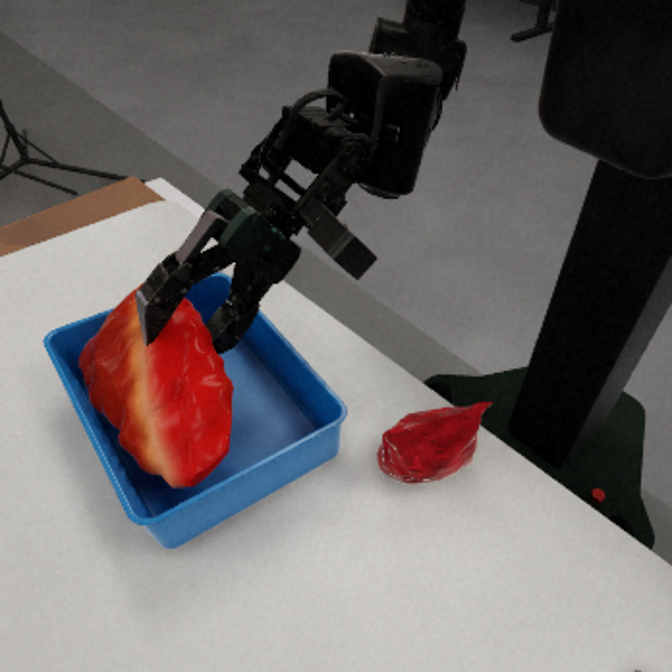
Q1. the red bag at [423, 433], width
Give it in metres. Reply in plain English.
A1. 0.072 m wide.

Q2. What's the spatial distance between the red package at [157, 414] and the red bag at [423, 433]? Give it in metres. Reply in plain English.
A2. Close to 0.250 m.

